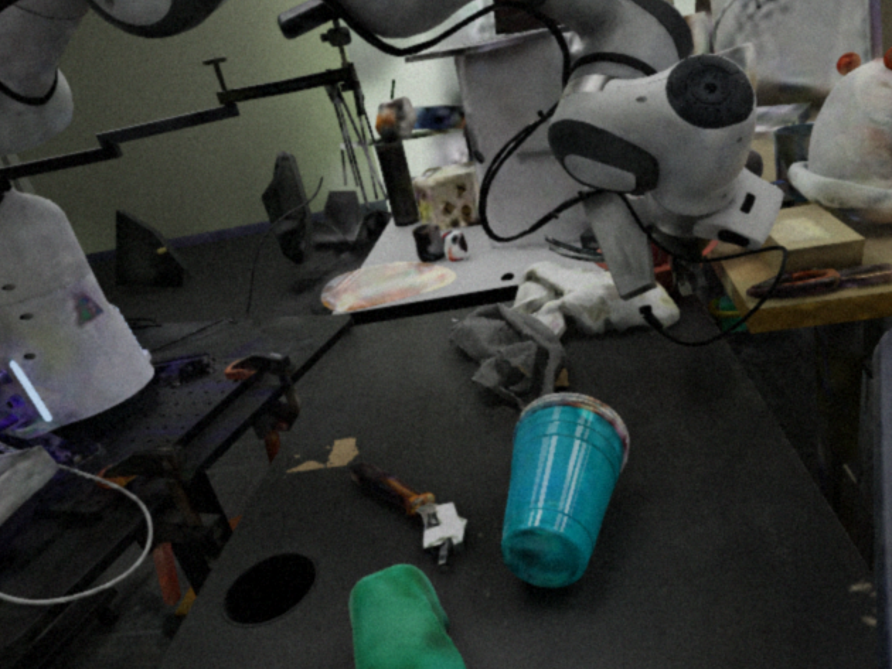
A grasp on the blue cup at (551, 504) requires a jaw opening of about 77mm.
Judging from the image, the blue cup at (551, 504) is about 146mm long.
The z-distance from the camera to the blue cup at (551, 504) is 463mm.
